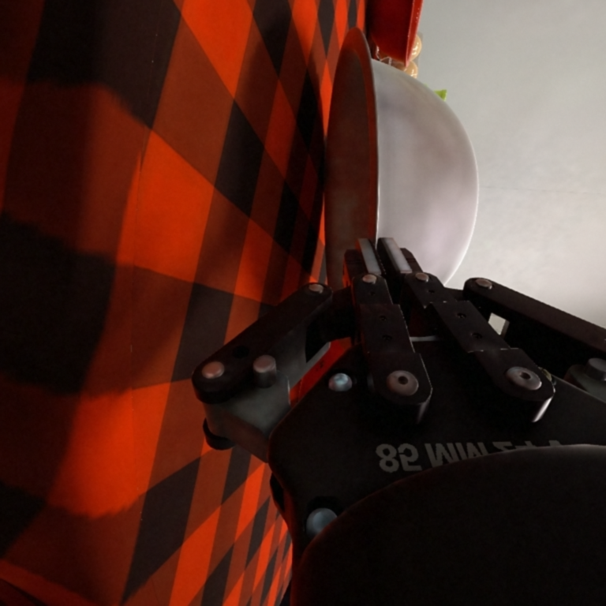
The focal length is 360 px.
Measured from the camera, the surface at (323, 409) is 0.082m away.
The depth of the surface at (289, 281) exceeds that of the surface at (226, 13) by 0.137m.
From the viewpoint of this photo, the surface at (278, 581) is 0.410m away.
